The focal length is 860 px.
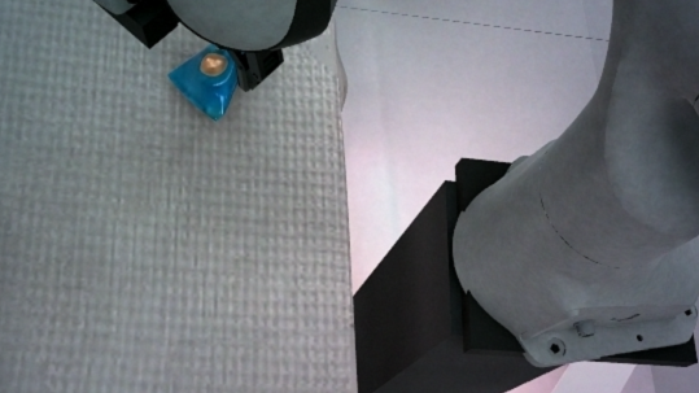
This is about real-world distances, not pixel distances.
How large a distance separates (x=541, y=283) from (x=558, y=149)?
0.370ft

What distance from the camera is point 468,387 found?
36.02 inches

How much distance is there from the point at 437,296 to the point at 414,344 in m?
0.078

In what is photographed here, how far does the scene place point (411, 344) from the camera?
2.685 ft

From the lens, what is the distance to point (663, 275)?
25.50 inches

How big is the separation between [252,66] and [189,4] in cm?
22.7

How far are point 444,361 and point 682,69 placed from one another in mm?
430

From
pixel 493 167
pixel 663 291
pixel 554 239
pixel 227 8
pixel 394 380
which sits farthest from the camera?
pixel 394 380

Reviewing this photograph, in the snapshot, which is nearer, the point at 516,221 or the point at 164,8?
the point at 164,8

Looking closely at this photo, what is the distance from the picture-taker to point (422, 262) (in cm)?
81.0

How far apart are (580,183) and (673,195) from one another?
59 millimetres

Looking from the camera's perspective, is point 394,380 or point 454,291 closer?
point 454,291

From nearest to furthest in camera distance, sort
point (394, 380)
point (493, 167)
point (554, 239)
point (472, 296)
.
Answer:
point (554, 239) < point (472, 296) < point (493, 167) < point (394, 380)

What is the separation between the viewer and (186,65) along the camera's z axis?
728 mm

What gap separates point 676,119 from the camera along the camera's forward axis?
0.501 metres

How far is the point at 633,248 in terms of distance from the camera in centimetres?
55.6

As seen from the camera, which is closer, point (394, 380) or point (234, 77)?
point (234, 77)

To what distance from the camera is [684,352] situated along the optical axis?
72.9 centimetres

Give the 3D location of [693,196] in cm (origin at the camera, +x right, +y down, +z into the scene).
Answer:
(20.7, 0.0, 51.5)

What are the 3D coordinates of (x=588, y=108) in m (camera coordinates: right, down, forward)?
(0.152, -0.056, 0.544)

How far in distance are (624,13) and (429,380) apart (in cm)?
51.3

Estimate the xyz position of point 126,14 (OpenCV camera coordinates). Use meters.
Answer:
(-0.139, -0.113, 0.532)

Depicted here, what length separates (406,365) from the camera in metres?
0.829
